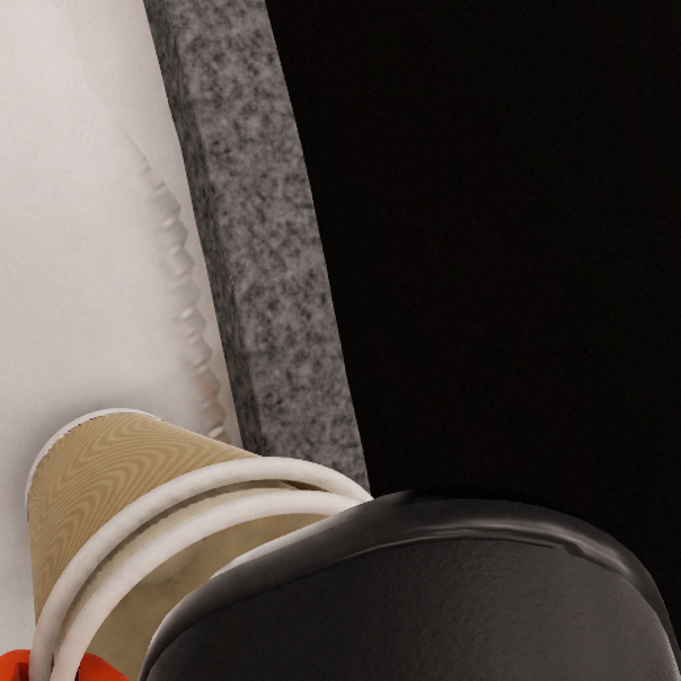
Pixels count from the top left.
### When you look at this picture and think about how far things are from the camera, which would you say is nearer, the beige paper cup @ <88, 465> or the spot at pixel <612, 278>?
The beige paper cup @ <88, 465>.

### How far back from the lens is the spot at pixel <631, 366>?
145.9 cm.

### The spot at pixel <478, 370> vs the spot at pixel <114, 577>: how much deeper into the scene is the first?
112.9 cm.

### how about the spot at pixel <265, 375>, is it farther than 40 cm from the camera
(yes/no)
No.

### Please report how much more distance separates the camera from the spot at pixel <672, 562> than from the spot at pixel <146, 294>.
135.7 cm.

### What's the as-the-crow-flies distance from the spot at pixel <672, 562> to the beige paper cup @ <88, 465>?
169.6 cm.

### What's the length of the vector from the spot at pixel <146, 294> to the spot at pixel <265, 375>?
4.4 cm.

